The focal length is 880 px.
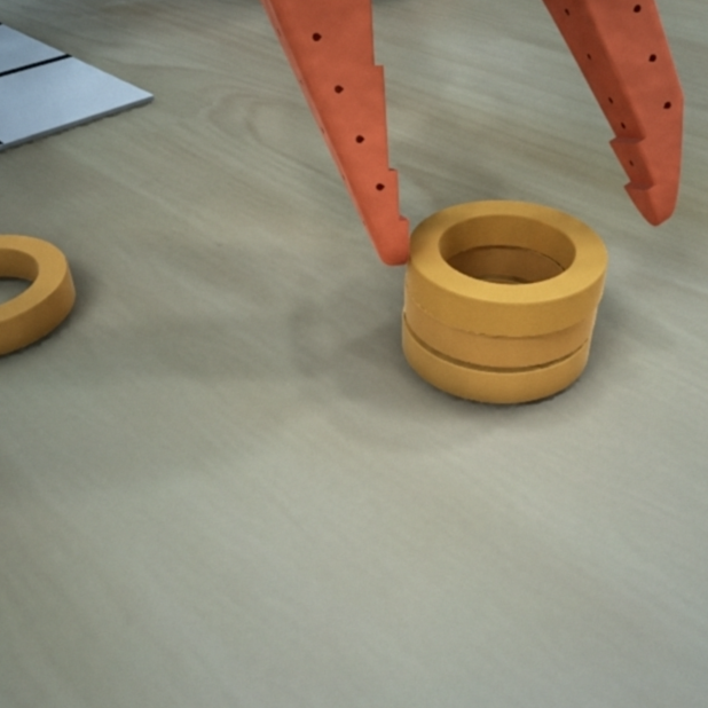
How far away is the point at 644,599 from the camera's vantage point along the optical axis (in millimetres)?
145

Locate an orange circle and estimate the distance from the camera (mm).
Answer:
(448,286), 172 mm

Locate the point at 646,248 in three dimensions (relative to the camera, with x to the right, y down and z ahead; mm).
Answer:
(78, -28, 233)

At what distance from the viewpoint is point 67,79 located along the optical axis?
33.3 centimetres

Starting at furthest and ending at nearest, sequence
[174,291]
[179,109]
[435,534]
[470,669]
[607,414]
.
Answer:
[179,109], [174,291], [607,414], [435,534], [470,669]

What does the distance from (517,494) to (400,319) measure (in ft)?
0.199

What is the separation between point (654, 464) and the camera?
0.170 m

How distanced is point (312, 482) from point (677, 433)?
74mm

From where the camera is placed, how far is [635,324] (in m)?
0.206

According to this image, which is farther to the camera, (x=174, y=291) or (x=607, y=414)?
(x=174, y=291)

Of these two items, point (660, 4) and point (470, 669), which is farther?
point (660, 4)

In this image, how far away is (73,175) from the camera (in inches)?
10.82

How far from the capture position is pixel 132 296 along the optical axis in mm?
221

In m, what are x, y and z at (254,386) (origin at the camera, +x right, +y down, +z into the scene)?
(-0.021, 0.007, 0.192)

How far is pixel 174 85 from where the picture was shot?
333 mm

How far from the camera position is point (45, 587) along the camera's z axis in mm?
152

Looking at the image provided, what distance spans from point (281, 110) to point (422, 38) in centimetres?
9.2

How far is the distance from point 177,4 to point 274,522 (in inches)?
12.87
